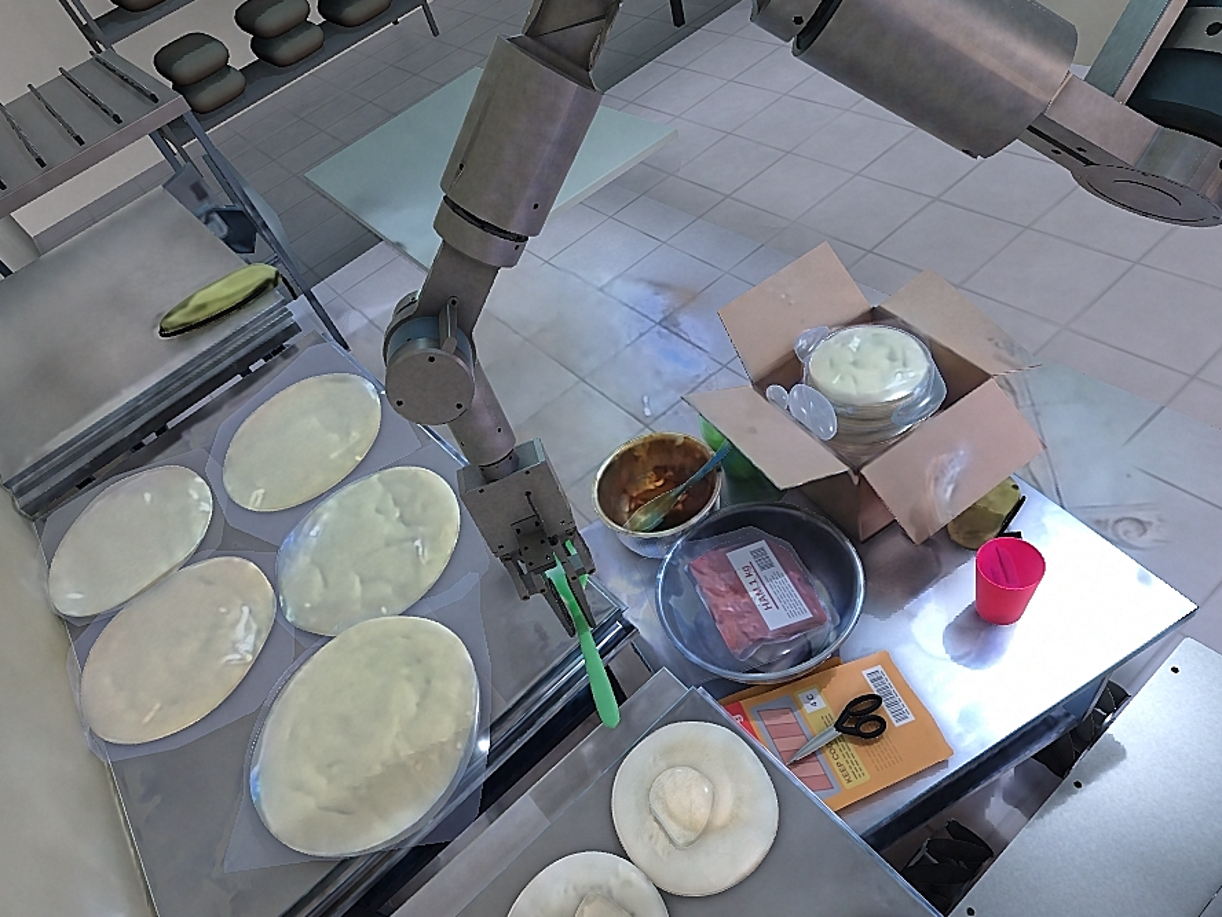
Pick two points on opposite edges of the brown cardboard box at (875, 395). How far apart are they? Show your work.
Physical size ~ 44.1 cm
Edge pixels: (751, 288), (987, 492)
Size in pixels = sqrt((987 - 751)**2 + (492 - 288)**2) = 312 px
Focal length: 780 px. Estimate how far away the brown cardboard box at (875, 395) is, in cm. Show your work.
Depth = focal length * physical size / size in pixels = 780 * 44.1 / 312 = 110.2 cm
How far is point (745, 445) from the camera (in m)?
0.995
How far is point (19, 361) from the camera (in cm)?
167.4
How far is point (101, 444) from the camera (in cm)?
143.7
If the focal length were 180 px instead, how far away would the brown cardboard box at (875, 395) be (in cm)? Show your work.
Depth = focal length * physical size / size in pixels = 180 * 44.1 / 312 = 25.4 cm
